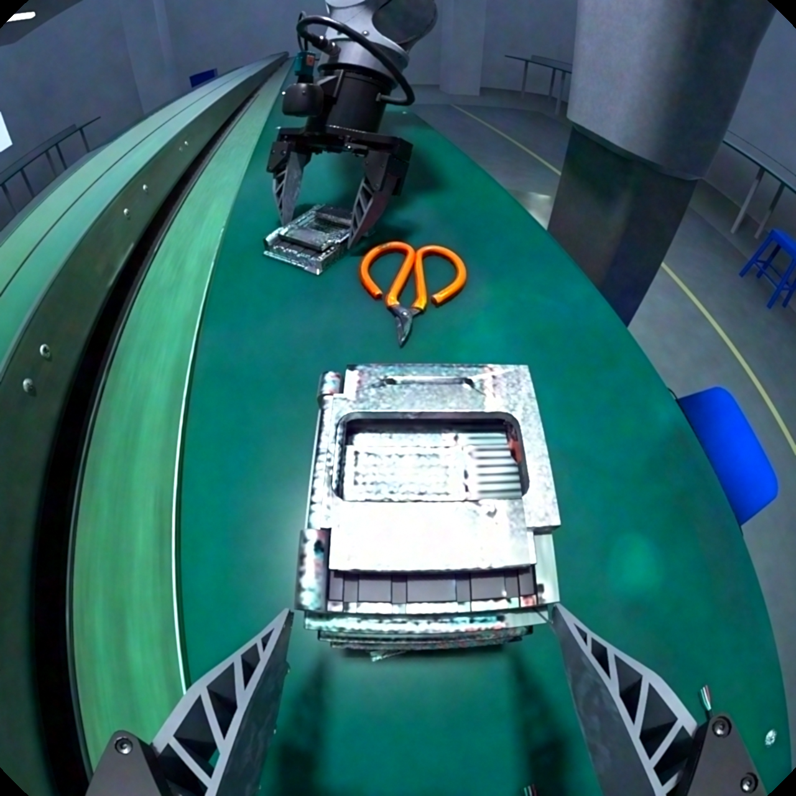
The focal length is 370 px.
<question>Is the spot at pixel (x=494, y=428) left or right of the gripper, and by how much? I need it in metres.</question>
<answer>right: 0.026 meters</answer>
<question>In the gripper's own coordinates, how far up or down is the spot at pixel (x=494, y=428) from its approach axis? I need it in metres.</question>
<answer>up: 0.049 meters</answer>
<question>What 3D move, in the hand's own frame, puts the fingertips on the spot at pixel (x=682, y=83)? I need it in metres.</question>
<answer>right: 0.207 meters / up: 0.276 meters / forward: 0.151 meters</answer>
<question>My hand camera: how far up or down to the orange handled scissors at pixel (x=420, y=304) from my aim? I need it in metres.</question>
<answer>up: 0.075 meters</answer>
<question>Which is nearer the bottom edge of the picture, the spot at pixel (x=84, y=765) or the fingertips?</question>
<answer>the spot at pixel (x=84, y=765)</answer>
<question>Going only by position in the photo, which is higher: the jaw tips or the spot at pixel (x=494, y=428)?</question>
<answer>the spot at pixel (x=494, y=428)</answer>
